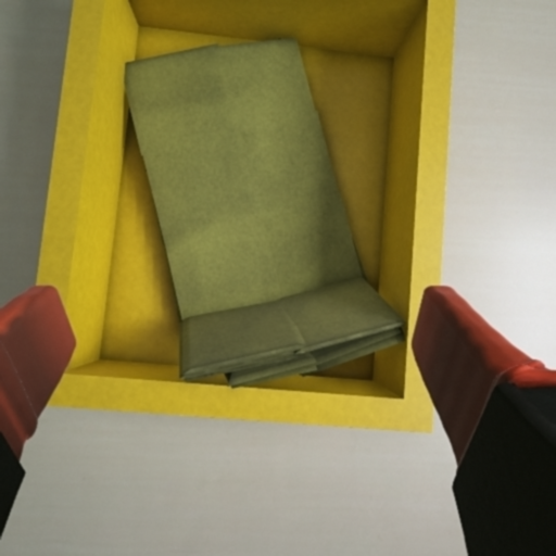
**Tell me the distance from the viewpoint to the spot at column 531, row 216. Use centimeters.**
39.5 cm.

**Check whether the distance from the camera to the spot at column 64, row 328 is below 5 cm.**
Nope.

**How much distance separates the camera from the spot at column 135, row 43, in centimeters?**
37.5 cm.

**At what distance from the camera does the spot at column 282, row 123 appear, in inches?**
14.4 in.

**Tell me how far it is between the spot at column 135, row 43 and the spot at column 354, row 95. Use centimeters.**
20.4 cm.

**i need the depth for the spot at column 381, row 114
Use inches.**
15.3 in.

